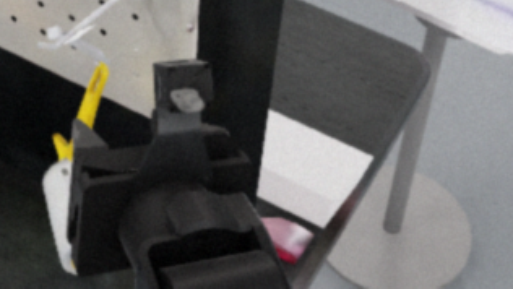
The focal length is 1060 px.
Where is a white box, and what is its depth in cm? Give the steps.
Location: (307, 164)
Edges: (286, 210), (321, 133)
Apparent size = √((321 - 286)² + (210 - 133)²) = 85 px
Real size ≈ 8.9 cm
Depth = focal length · real size / apparent size = 1060 · 8.9 / 85 = 111.0 cm
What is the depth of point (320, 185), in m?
1.064
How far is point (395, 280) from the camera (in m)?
1.889
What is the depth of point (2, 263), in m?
1.014
